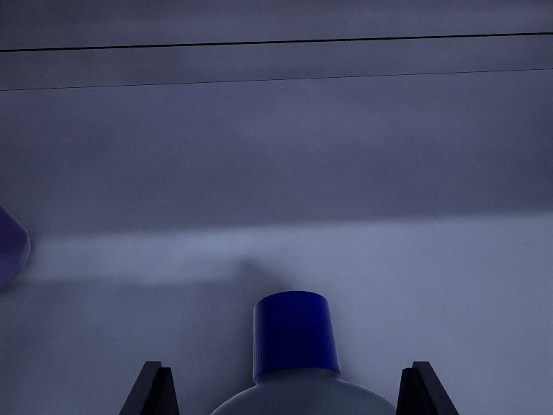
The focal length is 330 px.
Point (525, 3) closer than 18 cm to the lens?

Nope

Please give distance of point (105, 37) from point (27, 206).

16.9 cm

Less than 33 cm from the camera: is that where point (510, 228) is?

Yep

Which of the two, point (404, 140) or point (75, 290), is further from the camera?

Point (404, 140)

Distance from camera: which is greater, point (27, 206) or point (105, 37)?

Point (105, 37)

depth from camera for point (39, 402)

16.3 cm

